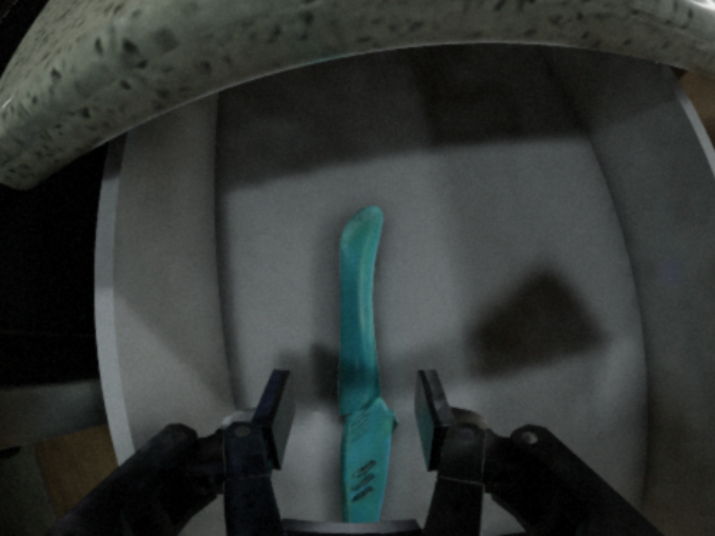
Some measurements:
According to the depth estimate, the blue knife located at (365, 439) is 5.7in from the camera.
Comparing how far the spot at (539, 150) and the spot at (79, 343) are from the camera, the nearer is the spot at (79, 343).
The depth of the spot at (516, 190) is 6.6in.
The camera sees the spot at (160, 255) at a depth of 5.0in.
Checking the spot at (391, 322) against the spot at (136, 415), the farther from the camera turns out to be the spot at (391, 322).
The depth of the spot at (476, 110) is 7.0in.
